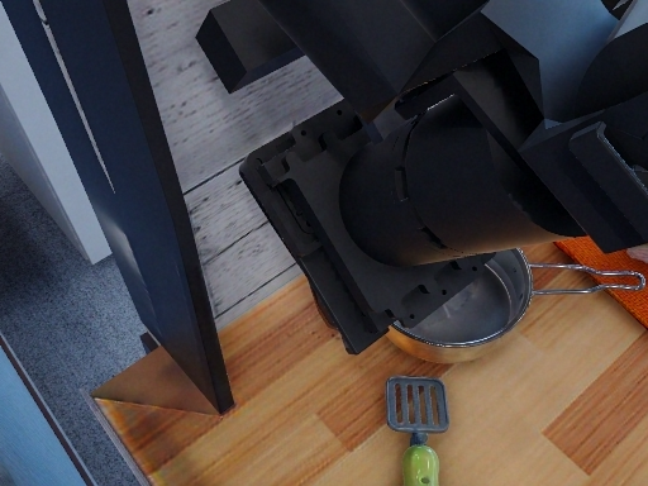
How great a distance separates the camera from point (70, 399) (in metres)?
1.013

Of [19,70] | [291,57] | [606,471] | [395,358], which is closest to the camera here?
[291,57]

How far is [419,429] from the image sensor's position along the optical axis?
355mm

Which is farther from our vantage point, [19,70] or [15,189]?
[15,189]

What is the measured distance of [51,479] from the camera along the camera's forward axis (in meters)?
0.594

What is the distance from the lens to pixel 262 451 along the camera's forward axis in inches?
14.48

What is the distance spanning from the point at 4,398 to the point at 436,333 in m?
0.457

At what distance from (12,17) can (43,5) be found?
4.0cm

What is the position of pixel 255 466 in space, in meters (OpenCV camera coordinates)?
(-0.037, 0.120, 0.363)

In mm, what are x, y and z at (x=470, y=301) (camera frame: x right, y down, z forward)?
(91, 37, 422)

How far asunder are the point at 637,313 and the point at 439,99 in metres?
0.275

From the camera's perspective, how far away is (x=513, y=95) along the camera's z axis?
0.188 metres

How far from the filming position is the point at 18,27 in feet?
0.845

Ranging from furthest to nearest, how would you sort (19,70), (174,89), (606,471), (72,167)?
(72,167), (19,70), (606,471), (174,89)

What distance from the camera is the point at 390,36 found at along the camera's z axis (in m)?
0.184

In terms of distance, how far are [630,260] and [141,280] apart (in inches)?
11.82

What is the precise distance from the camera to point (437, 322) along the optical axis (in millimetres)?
414

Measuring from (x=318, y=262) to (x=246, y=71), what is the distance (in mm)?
96

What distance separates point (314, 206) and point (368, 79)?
3.60 inches

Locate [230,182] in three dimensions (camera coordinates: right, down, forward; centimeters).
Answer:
(-4.7, -3.1, 34.3)

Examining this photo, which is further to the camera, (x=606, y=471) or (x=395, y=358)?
(x=395, y=358)

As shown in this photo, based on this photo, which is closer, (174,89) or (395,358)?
(174,89)

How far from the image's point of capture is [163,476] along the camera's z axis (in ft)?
1.185
